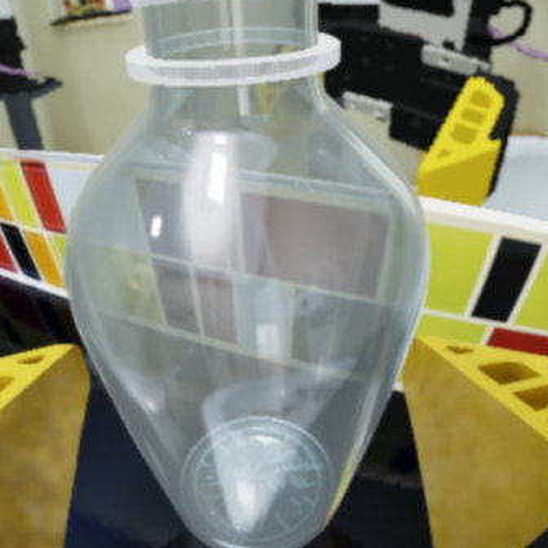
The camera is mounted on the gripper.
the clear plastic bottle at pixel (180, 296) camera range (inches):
1.8
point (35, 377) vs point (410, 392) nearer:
point (35, 377)
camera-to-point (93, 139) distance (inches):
5.6
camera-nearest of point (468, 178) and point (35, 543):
point (35, 543)
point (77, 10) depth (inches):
4.3
